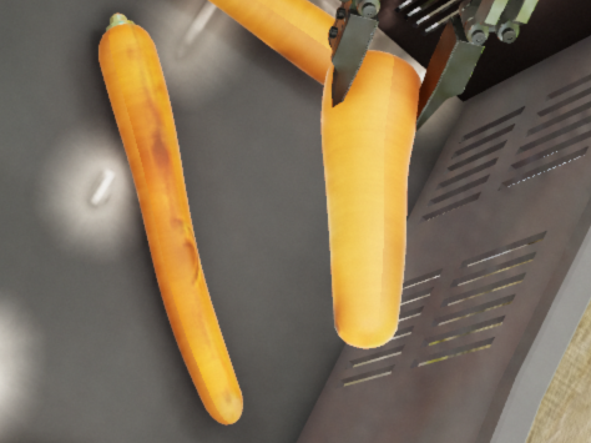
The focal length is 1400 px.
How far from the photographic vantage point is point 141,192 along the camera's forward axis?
0.79m

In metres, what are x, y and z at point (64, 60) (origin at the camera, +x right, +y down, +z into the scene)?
(-0.133, -0.092, 0.805)

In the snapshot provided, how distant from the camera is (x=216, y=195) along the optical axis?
2.744ft

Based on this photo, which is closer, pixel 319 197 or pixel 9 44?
pixel 9 44

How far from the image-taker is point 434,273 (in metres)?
0.82

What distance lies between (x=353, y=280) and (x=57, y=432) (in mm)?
233

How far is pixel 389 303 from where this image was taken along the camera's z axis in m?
0.59

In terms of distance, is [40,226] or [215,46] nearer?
[40,226]

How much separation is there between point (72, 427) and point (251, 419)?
11.0 cm

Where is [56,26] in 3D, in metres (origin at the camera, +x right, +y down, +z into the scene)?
(-0.138, -0.112, 0.808)

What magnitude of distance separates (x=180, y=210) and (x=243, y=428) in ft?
0.43

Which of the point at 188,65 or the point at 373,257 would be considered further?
the point at 188,65

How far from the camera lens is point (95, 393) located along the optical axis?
2.513 ft

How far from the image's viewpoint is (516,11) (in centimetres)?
60.1

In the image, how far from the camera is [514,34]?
2.000 ft

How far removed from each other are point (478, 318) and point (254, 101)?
214mm

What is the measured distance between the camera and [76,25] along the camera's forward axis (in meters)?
0.81

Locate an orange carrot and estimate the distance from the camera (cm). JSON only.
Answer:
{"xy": [375, 159], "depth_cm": 62.2}
